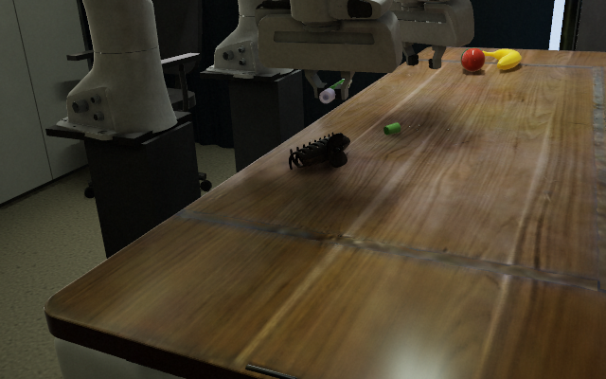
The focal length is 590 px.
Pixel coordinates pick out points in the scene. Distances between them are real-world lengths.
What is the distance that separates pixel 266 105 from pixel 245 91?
0.213ft

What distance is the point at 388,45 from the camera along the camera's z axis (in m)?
0.75

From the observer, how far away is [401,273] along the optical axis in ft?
1.90

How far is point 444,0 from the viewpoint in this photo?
934 millimetres

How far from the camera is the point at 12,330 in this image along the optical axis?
1.98 m

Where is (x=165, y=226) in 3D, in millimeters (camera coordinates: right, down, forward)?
(-163, 44, 696)

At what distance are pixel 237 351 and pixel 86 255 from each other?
2143mm

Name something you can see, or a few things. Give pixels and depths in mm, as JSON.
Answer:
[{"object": "yellow banana", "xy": [508, 61], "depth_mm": 1396}, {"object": "colourful maraca", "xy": [475, 60], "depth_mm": 1375}]

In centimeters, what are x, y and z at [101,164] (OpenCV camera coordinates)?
(-36.4, -4.5, 106.2)

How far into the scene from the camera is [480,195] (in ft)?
2.44

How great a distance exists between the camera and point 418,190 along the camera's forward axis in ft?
2.51

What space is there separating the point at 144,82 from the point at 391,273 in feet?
2.04

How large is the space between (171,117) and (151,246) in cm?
46.5

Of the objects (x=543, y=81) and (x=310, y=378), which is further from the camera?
(x=543, y=81)

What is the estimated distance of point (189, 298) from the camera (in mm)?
551

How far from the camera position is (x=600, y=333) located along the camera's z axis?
0.48m

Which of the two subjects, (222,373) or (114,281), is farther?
(114,281)

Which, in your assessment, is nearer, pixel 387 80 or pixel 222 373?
pixel 222 373
